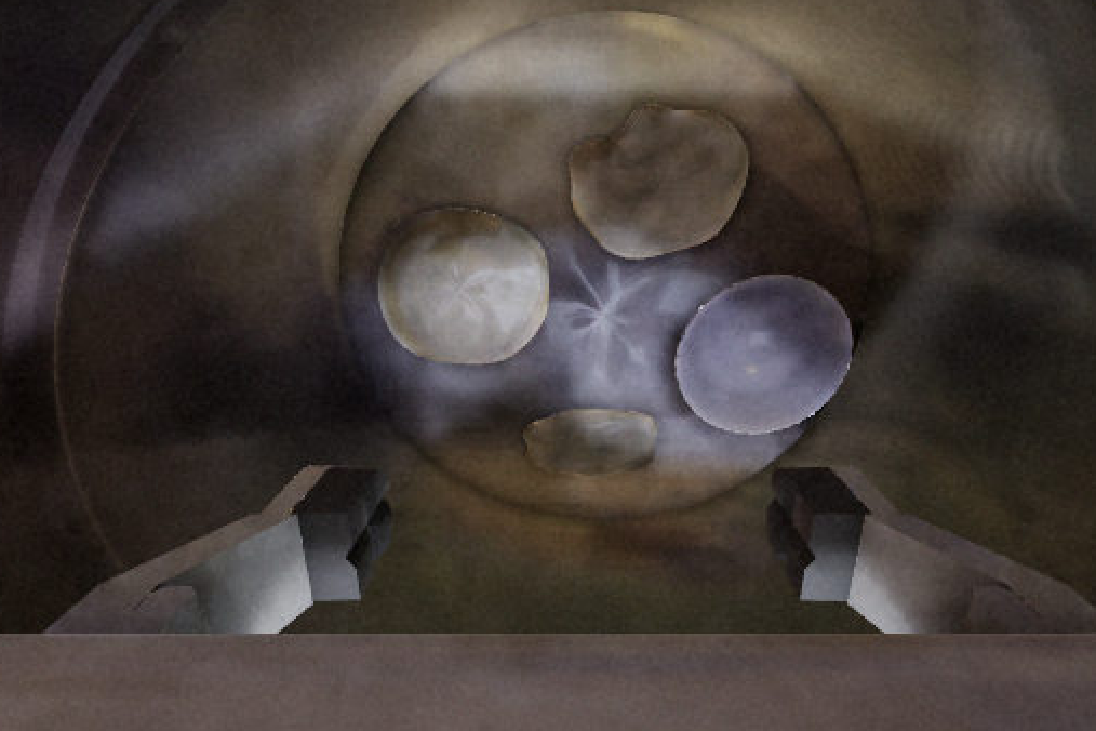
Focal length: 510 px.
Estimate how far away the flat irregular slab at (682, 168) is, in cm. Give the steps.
Real span ~ 13.5 cm
Edge pixels: (586, 228), (739, 133)
Apparent span = sqrt((739 - 586)**2 + (228 - 133)**2) = 180 px
Distance = focal length * real span / apparent span = 510 * 13.5 / 180 = 38.2 cm
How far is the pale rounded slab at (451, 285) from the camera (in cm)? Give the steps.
Real span ~ 14.7 cm
Edge pixels: (376, 285), (549, 285)
Apparent span = 549 - 376 = 173 px
Distance = focal length * real span / apparent span = 510 * 14.7 / 173 = 43.3 cm
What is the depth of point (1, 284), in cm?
15.8
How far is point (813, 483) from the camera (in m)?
0.092
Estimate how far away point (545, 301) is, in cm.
44.1
